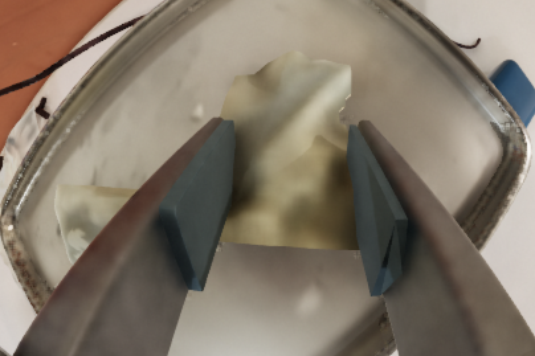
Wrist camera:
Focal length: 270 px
From where the fingers are now, what move reaches the black cable at (x=58, y=64)? Give all three directions. Answer in mm.
=> Left by 149 millimetres / up by 38 millimetres / forward by 55 millimetres.
